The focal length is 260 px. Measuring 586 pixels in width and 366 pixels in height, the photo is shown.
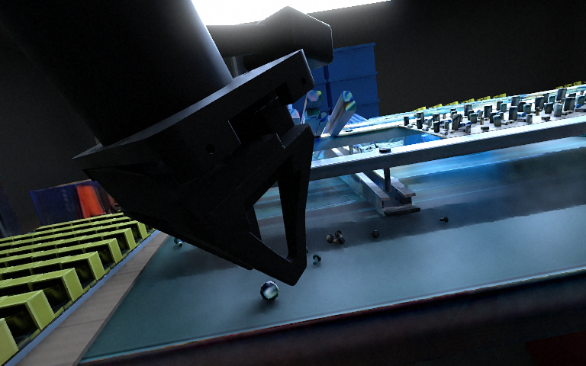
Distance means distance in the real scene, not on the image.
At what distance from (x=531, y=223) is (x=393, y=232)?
0.095 meters

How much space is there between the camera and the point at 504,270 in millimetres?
142

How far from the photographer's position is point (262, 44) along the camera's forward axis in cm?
13.5

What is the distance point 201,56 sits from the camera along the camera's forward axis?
0.086 m

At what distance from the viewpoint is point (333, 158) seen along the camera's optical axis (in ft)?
0.853

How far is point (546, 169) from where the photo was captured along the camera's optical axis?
0.984 feet

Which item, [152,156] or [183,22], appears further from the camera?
[183,22]

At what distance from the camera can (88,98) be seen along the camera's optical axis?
7.7cm

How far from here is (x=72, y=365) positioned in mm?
121

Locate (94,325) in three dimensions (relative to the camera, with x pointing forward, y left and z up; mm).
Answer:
(147, 113, -81)

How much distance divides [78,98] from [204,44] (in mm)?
42

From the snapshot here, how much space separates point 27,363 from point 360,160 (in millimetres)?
252

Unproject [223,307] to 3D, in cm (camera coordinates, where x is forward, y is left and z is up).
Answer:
(14.9, 4.0, -7.2)

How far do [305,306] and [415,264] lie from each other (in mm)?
75

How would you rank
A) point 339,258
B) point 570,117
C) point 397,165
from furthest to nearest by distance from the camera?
point 570,117 → point 397,165 → point 339,258

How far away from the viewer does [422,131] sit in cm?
31.4

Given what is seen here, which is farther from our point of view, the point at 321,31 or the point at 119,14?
the point at 321,31
